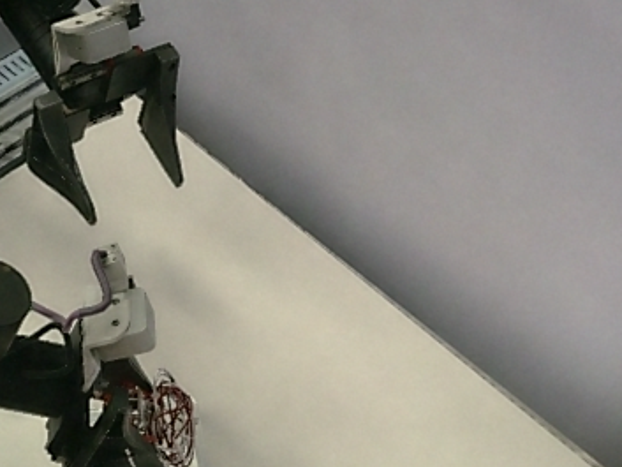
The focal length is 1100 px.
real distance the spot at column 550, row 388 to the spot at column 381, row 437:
17.9 cm
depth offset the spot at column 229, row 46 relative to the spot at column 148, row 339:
40.6 cm
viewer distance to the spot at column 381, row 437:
103.8 cm
